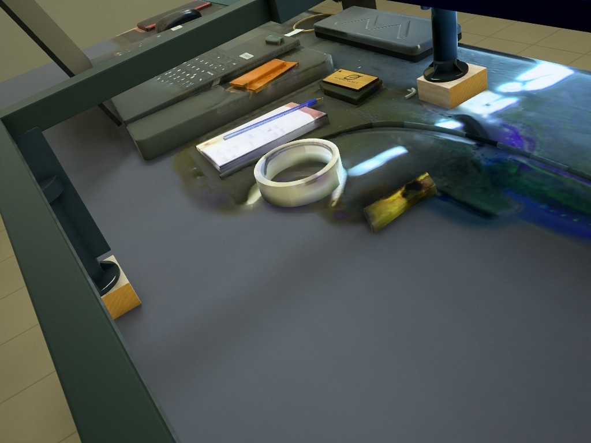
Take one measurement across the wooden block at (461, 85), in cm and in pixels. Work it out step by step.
True span ≈ 7.7 cm
Opposite edges: (419, 97), (487, 78)
Span in pixels = √((487 − 419)² + (97 − 78)²) = 71 px
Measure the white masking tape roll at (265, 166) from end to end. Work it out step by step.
True span ≈ 8.5 cm
Opposite edges: (258, 186), (340, 159)
Span in pixels = √((340 − 258)² + (186 − 159)²) = 86 px
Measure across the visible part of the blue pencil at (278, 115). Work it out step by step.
True span ≈ 13.8 cm
Opposite edges: (224, 139), (323, 97)
Span in pixels = √((323 − 224)² + (139 − 97)²) = 108 px
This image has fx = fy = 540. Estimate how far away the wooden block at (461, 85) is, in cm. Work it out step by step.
Depth = focal length × true span ÷ span in pixels = 540 × 7.7 ÷ 71 = 58.6 cm
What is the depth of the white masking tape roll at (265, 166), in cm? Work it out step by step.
Depth = focal length × true span ÷ span in pixels = 540 × 8.5 ÷ 86 = 53.4 cm
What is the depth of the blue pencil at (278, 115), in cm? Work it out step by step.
Depth = focal length × true span ÷ span in pixels = 540 × 13.8 ÷ 108 = 69.0 cm
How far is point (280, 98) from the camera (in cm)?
74.5
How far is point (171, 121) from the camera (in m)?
0.700
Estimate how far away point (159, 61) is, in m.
0.424
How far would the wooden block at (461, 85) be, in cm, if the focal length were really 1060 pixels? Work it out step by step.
Depth = focal length × true span ÷ span in pixels = 1060 × 7.7 ÷ 71 = 115.0 cm
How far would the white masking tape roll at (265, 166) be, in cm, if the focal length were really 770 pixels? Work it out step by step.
Depth = focal length × true span ÷ span in pixels = 770 × 8.5 ÷ 86 = 76.1 cm
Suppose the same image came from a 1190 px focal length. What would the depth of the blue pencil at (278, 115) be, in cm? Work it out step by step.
Depth = focal length × true span ÷ span in pixels = 1190 × 13.8 ÷ 108 = 152.1 cm
